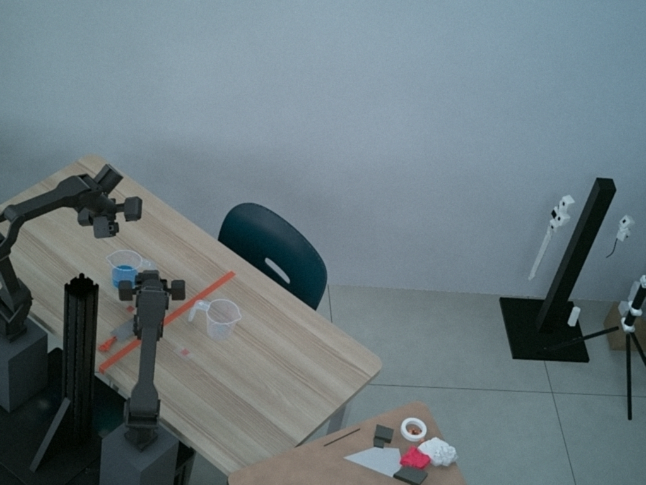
<question>Give me the depth of the silver metal plate at (122, 331). Reply in plain English.</question>
<answer>The silver metal plate at (122, 331) is at a depth of 3.45 meters.</answer>
<question>Looking at this photo, is the spot at pixel (275, 289) or the spot at pixel (481, 363) farther from where the picture was taken? Reply in plain English.</question>
<answer>Of the pair the spot at pixel (275, 289) and the spot at pixel (481, 363), the one farther out is the spot at pixel (481, 363).</answer>
<question>Depth to the empty clear measuring cup at (226, 311), please. Reply in plain English.</question>
<answer>The depth at the empty clear measuring cup at (226, 311) is 3.51 meters.</answer>
<question>What's the camera's distance to the spot at pixel (595, 432)? Reply in plain English.</question>
<answer>Measured from the camera, the spot at pixel (595, 432) is 4.44 meters away.</answer>
<question>camera to the spot at pixel (173, 320) distance pls
Reply in plain English.</question>
<answer>The camera sees the spot at pixel (173, 320) at a depth of 3.52 meters.</answer>
<question>The spot at pixel (444, 64) is how far from the camera? Reply in plain English.</question>
<answer>From the lens, the spot at pixel (444, 64) is about 4.04 meters away.</answer>
<question>What's the depth to the spot at pixel (89, 371)? Reply in plain English.</question>
<answer>The z-distance from the camera to the spot at pixel (89, 371) is 3.25 meters.</answer>
<question>Quick sanity check: the spot at pixel (64, 159) more than 1.9 meters out from the camera?</question>
<answer>yep</answer>
